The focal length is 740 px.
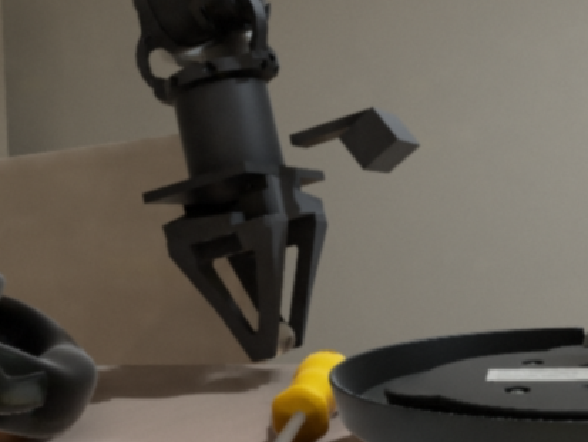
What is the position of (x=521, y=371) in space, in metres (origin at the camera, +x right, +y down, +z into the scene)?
(0.073, 0.048, 0.239)

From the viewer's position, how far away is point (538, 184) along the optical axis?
218.1 cm

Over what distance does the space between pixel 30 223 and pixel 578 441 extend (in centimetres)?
87.4

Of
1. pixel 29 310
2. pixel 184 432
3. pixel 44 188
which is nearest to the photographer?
pixel 184 432

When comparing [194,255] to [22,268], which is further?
[22,268]

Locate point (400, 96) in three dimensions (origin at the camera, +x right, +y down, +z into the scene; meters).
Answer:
(0.340, -0.398, 2.326)

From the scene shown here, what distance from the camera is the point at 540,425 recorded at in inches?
6.42

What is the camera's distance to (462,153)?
2260mm

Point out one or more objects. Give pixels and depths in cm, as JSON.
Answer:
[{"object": "yellow handled screwdriver", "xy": [303, 421], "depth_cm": 27.5}]

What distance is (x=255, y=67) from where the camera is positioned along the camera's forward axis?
1.349ft

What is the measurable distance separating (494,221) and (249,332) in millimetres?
1933

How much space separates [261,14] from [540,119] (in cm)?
193.1

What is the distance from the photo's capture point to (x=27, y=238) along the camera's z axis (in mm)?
940

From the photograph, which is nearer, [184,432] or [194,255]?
[184,432]

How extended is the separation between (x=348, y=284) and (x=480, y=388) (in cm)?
218.2

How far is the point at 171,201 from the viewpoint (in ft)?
1.348

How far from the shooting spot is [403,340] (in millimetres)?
2330

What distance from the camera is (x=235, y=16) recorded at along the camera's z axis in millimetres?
418
